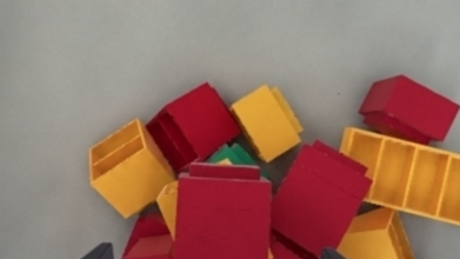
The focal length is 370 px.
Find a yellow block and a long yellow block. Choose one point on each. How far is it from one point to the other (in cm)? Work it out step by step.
Yellow block: pixel (138, 170), depth ≈ 18.1 cm
Long yellow block: pixel (400, 173), depth ≈ 18.1 cm
Difference in the image plane ≈ 12.7 cm
Depth difference = 18.1 - 18.1 = 0.0 cm
Straight-line distance = √(difference in the image plane² + depth difference²) = √(12.7² + 0.0²) = 12.7 cm
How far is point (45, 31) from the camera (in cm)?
20.9
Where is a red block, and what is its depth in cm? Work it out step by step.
Pixel: (232, 217)
Edge pixels: (176, 213), (270, 218)
Size in the image = √((270 - 176)² + (218 - 213)²) = 94 px
Physical size ≈ 3.1 cm
Depth = focal length × physical size / size in the image = 370 × 3.1 / 94 = 12.2 cm
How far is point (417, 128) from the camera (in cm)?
17.6
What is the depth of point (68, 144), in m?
0.206
